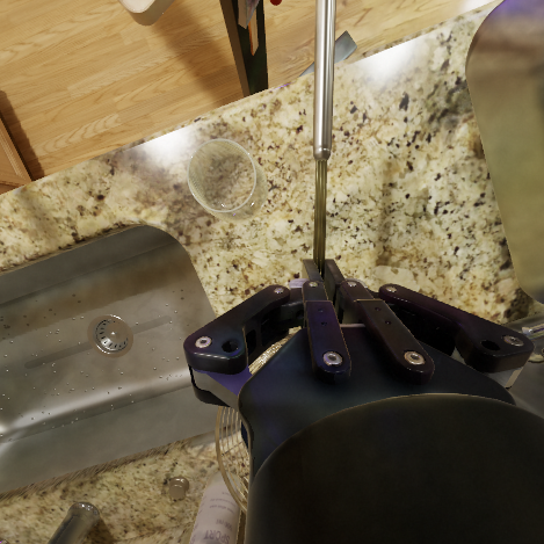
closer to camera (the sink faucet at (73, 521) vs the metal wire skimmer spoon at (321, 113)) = the metal wire skimmer spoon
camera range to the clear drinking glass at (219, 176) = 0.335m
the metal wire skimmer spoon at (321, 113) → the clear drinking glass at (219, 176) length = 0.216m
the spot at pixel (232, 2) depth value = 0.448m
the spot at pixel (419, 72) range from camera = 0.315m
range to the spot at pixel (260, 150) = 0.337m
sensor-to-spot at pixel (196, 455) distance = 0.419m
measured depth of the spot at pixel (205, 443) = 0.417m
